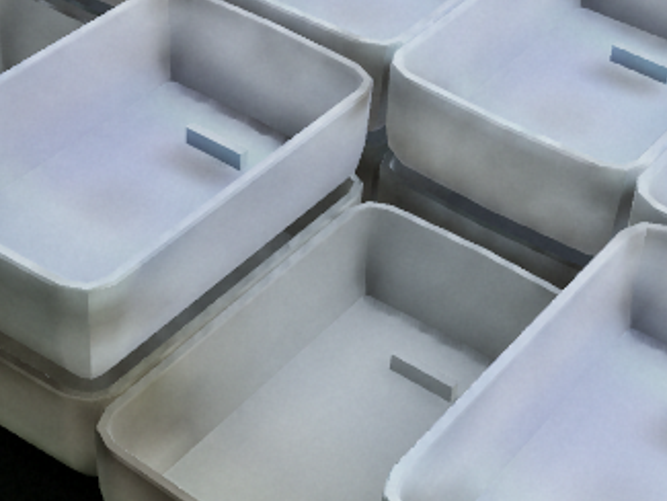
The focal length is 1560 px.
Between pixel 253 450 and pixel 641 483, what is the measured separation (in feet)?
0.17

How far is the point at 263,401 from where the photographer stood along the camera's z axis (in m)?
0.21

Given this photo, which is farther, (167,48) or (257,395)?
(167,48)

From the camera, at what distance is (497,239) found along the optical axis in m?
0.21

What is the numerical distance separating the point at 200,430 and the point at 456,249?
0.04m

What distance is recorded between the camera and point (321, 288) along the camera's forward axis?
21.5 cm

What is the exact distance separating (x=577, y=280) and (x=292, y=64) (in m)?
0.06

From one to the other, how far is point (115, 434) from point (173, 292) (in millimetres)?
18

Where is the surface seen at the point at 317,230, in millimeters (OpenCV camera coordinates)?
(-2, -3, 212)

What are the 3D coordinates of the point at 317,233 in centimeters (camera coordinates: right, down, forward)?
(-0.2, -0.2, 21.2)

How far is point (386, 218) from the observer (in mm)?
217

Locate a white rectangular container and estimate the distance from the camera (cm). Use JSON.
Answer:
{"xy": [37, 243], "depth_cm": 20.3}

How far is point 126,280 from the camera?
6.95 inches

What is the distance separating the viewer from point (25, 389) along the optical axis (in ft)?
0.62

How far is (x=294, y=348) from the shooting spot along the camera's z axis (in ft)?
0.70

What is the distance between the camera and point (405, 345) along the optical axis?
0.717 ft
